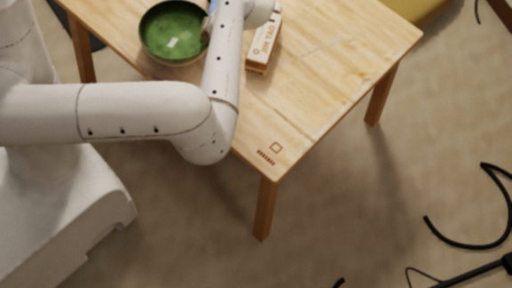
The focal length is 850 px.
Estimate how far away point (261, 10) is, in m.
1.850
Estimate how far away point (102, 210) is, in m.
2.153
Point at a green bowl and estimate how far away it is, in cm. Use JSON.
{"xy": [168, 36], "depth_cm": 217.0}
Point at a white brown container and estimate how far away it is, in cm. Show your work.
Pixel: (259, 60)
Edge pixels: (252, 38), (275, 46)
Span in the image = √((275 − 252)² + (46 − 38)²) = 24 px
Real span ≈ 6.0 cm
Depth = focal length × real span / span in the image = 850 × 6.0 / 24 = 212.5 cm
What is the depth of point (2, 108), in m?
1.596
